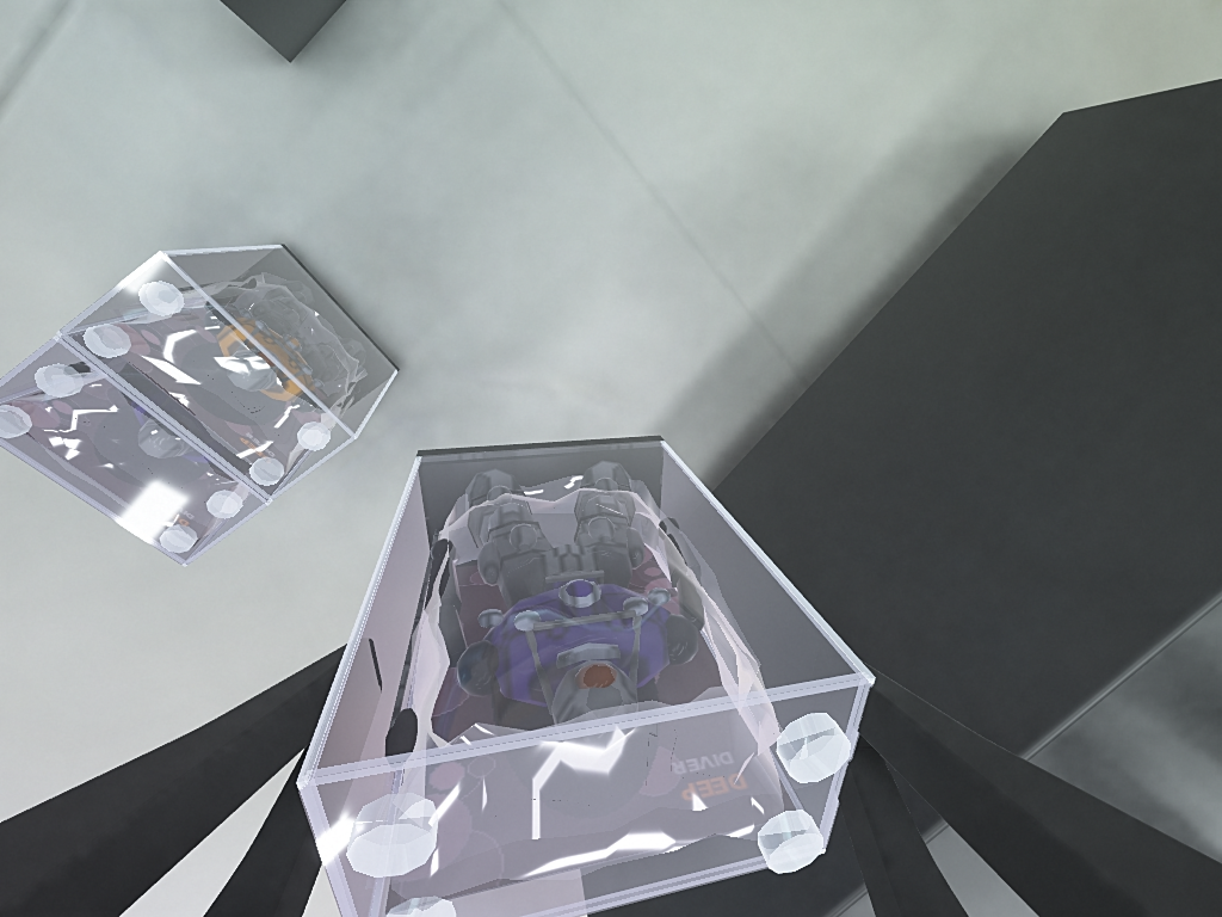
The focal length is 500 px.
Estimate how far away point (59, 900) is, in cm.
4.4
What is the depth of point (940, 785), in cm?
6.5
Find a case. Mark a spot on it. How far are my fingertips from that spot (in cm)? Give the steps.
Where the fingertips would meet: at (596, 665), depth ≈ 10.2 cm
Case: at (629, 742), depth ≈ 7.3 cm
Forward = object depth - fingertip depth = 7.3 - 10.2 = -2.9 cm
Right of the fingertips ≈ 0.6 cm
Down from the fingertips ≈ 0.0 cm
Total distance = √(forward² + right² + down²) = √((-2.9)² + 0.6² + 0.0²) = 3.0 cm
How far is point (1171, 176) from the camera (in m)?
0.222
